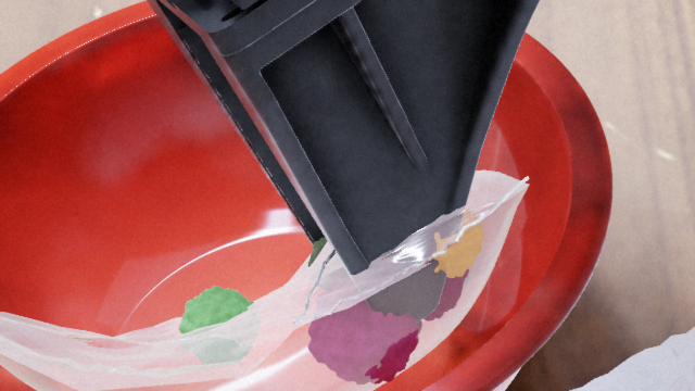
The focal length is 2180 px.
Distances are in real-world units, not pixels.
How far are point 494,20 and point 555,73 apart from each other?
7.4 centimetres

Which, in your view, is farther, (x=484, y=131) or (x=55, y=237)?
(x=55, y=237)

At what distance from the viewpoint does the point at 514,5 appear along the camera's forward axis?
42.6 cm

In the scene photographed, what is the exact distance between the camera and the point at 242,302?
0.46 meters

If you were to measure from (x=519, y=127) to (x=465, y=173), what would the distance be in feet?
0.25

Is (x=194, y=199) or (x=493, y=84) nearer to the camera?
(x=493, y=84)

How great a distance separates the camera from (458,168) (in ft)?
1.45

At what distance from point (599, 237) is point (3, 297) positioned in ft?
0.49

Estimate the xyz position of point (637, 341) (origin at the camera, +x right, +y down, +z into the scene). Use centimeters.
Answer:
(6.8, 3.4, 51.2)

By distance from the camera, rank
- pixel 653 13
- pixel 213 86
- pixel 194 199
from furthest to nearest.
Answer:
pixel 653 13
pixel 194 199
pixel 213 86

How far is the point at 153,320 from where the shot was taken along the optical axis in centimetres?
53.6

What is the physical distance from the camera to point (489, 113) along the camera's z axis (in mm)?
436

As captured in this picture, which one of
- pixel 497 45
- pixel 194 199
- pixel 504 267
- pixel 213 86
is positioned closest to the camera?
pixel 497 45

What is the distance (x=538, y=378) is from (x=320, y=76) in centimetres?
11.7

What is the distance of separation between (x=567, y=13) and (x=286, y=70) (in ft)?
0.66

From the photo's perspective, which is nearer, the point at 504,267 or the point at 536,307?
the point at 536,307

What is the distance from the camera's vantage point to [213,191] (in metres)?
0.56

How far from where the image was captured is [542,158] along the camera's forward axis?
1.661 feet

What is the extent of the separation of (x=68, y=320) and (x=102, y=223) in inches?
1.14

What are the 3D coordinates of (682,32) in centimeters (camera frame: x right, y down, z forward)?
(9.1, -4.5, 59.4)

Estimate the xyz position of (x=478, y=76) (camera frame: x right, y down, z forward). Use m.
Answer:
(0.026, -0.024, 0.437)

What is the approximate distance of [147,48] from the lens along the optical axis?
21.45 inches

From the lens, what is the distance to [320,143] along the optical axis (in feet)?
1.41
